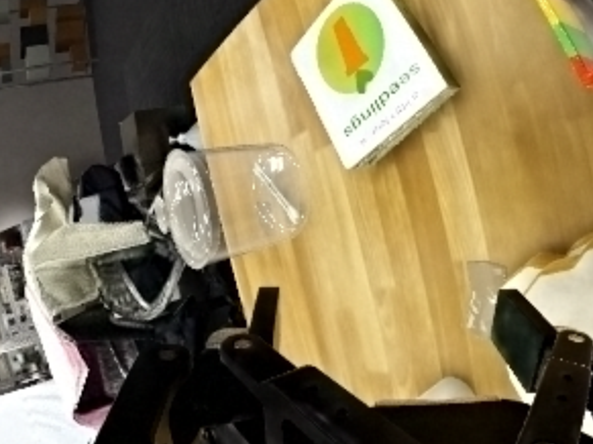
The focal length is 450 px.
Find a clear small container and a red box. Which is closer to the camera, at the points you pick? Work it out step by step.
Clear small container: at (259, 208), depth ≈ 32.5 cm
Red box: at (585, 49), depth ≈ 9.7 cm
Comparison: 9.7 < 32.5
Closer: red box
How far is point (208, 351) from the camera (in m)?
0.120
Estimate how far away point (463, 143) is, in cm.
23.3
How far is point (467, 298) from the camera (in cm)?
25.7
